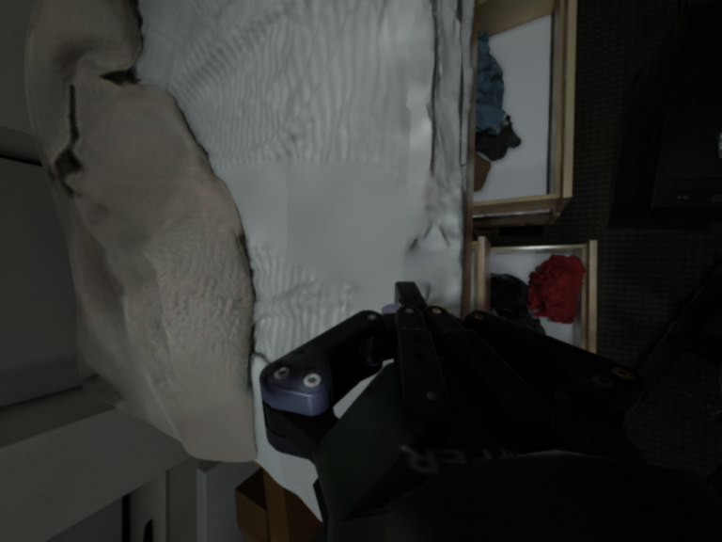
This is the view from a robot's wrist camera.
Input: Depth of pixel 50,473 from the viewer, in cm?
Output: Pixel 50,473 sits about 119.7 cm away.
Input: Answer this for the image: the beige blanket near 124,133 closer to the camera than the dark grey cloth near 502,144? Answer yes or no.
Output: Yes
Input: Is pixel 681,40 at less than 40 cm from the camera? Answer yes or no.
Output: No
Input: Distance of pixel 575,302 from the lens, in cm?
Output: The camera is 85.7 cm from pixel 575,302.
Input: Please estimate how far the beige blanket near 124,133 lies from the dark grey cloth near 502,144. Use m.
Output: Best guess: 1.104 m.
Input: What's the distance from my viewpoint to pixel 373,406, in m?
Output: Looks like 0.076 m.
